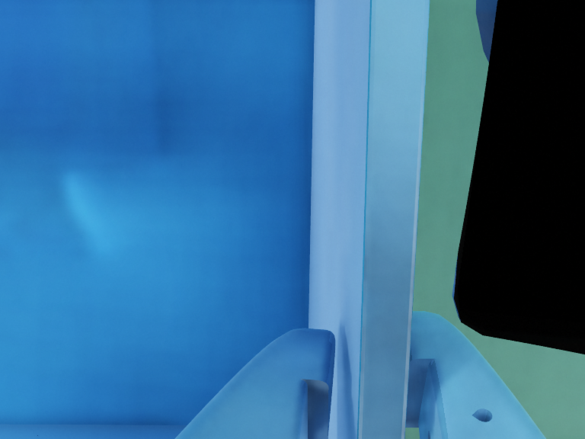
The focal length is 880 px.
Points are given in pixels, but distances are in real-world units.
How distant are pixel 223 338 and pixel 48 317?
0.104ft

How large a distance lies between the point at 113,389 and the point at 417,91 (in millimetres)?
114

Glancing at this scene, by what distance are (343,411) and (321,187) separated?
0.125 feet

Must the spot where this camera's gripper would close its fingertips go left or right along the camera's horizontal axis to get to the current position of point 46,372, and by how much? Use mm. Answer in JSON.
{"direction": "left", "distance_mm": 42}

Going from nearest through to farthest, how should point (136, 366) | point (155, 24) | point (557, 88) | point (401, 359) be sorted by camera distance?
point (557, 88) < point (401, 359) < point (155, 24) < point (136, 366)

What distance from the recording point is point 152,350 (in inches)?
6.33

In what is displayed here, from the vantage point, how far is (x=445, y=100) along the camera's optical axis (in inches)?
6.46

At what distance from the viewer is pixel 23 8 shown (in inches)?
5.33

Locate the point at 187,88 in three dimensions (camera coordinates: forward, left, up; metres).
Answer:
(0.141, 0.017, 0.021)

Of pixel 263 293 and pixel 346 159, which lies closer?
pixel 346 159

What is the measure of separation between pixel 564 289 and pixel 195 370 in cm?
14.8

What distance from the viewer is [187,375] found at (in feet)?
0.535

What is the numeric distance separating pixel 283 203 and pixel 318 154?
0.021 meters

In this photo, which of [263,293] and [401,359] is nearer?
[401,359]

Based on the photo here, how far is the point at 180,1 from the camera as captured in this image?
0.444 feet

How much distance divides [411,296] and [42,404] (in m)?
0.112

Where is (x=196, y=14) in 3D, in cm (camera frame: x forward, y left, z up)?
(13.6, 1.5, 3.2)

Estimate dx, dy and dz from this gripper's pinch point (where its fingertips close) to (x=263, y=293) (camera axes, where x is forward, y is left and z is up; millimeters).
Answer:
(61, 2, -2)

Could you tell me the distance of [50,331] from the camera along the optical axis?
0.159 m

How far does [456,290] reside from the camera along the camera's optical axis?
0.018 m

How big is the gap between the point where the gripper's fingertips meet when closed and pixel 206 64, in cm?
5.8

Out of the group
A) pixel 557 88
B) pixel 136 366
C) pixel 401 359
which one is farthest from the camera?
pixel 136 366

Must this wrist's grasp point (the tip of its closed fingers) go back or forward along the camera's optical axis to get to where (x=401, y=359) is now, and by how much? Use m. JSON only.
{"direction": "back", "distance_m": 0.019}

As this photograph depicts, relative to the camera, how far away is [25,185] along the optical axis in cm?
14.7

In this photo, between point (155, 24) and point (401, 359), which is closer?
point (401, 359)

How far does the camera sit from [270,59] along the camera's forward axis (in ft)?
0.457

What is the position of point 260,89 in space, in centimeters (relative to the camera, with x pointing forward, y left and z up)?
(14.1, 0.5, 2.1)
